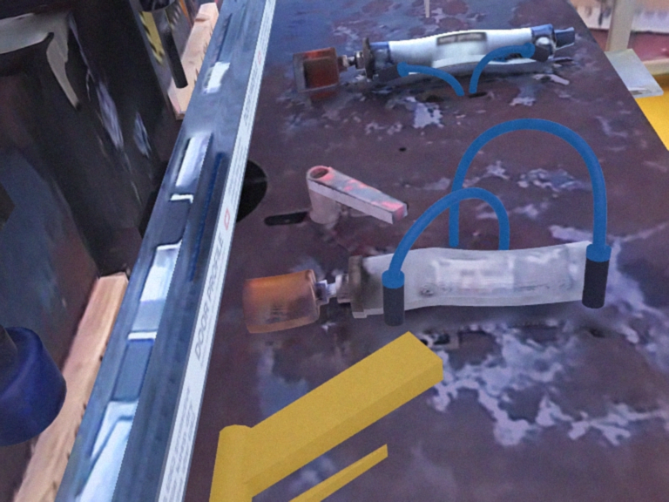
Would you say the long profile bar near 165,361 lies more than 740 millimeters from where the camera is? True or false?
Answer:
false
Is the yellow air blow gun near 245,460 or point 334,204 the nearer one?
Answer:
Of the yellow air blow gun near 245,460 and point 334,204, the shallower in depth is the yellow air blow gun near 245,460.
Depth estimate for point 368,386, please.
Answer:
Relative to the camera, point 368,386 sits at a depth of 315 millimeters.
For point 366,424 and point 239,8, which is farther from the camera?
Answer:
Between point 366,424 and point 239,8, the one lying at greater depth is point 239,8.
What distance separates point 412,349 from the camera?
Answer:
The scene depth at point 412,349 is 328 millimeters.
Report the depth value at point 237,152.
Answer:
The image puts point 237,152 at a depth of 475 millimeters.
Please report the distance between the lens and point 466,155.
Answer:
In this image, the depth of point 466,155 is roughly 379 millimeters.
Judging from the image, how far is the long profile bar near 165,361 from point 237,152?
Answer:
A string stretched from the long profile bar near 165,361 to point 237,152 would measure 198 millimeters.
